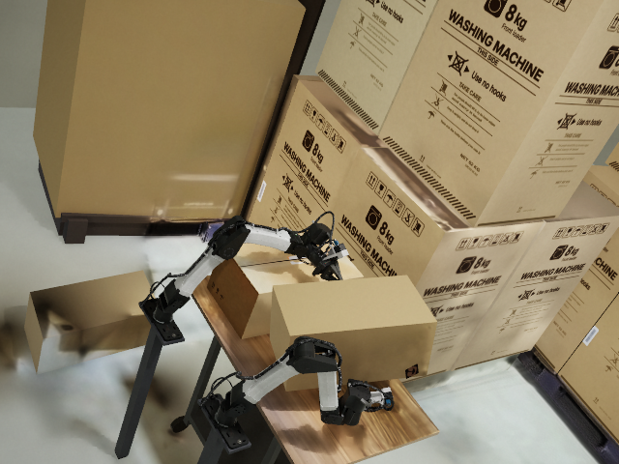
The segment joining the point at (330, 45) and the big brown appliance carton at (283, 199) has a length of 0.83 metres.
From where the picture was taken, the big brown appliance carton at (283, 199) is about 3.77 metres away.
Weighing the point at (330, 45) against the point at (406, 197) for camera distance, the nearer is the point at (406, 197).
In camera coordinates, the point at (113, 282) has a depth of 3.34 metres.
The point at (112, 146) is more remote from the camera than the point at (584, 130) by 0.64 metres.
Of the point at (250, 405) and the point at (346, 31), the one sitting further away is the point at (346, 31).
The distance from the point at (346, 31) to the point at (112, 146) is 1.30 metres.
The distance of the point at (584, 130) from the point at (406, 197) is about 0.78 metres.
